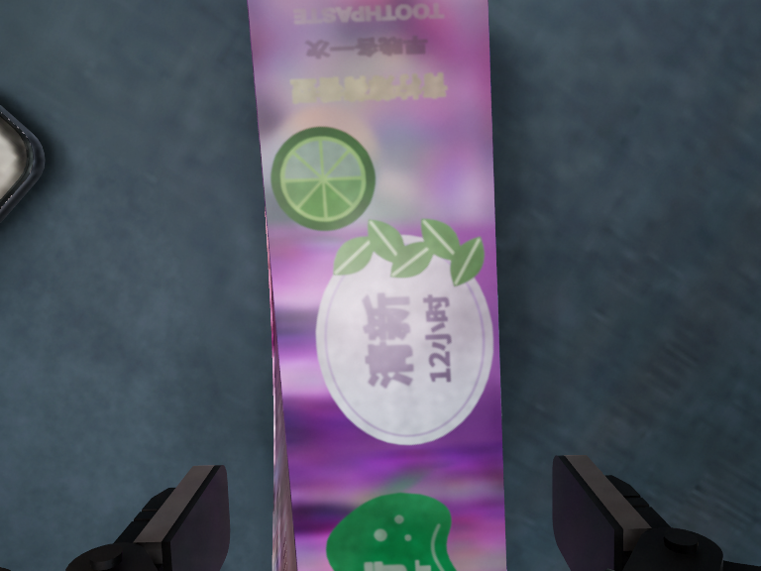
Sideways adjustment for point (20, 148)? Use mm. left by 103mm
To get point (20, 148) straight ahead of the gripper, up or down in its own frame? up
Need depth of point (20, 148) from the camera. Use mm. 167mm
